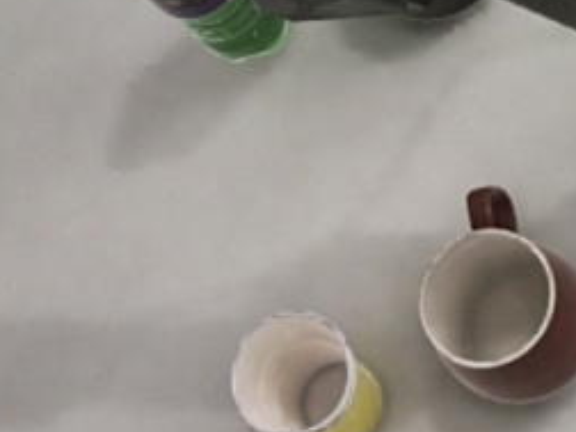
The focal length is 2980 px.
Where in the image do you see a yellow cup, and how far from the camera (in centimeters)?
(369,403), 172.5 centimeters

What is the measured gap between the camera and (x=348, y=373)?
167.0cm

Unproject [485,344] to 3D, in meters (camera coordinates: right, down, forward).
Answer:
(0.115, 0.075, 1.733)

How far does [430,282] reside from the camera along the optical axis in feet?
5.500

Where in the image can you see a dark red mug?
(524, 334)

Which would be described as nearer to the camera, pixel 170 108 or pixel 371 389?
pixel 371 389

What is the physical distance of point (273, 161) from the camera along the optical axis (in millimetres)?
1819

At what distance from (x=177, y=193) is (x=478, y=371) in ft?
0.903

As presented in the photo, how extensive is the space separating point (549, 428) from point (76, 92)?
15.23 inches

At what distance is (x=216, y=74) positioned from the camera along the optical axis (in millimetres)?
1849

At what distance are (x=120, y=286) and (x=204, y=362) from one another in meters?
0.077

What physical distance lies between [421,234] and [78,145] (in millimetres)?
239

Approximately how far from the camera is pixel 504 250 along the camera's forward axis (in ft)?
5.627

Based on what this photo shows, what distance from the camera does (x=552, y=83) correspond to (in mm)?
1767

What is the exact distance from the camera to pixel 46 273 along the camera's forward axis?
1855 millimetres

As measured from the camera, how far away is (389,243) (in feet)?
5.832

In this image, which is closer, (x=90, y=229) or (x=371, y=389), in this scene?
(x=371, y=389)

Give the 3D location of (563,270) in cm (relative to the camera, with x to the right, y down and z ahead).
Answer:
(15.4, 3.1, 166.2)
